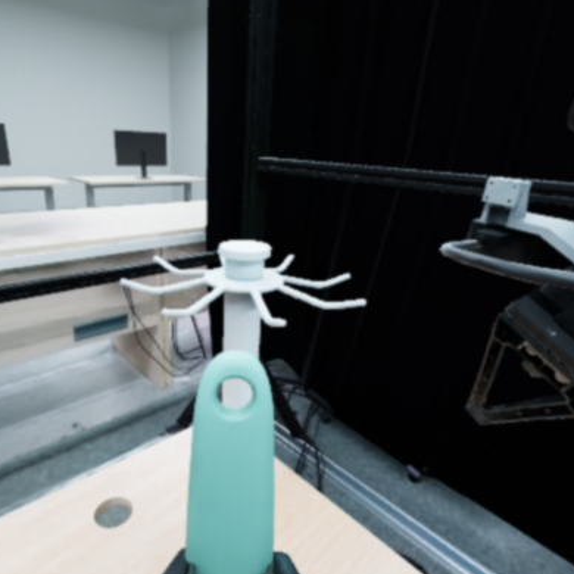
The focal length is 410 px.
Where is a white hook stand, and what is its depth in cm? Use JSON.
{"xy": [243, 264], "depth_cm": 18.8}
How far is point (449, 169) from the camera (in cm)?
125.7
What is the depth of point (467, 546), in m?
1.200
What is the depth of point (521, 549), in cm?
119.9
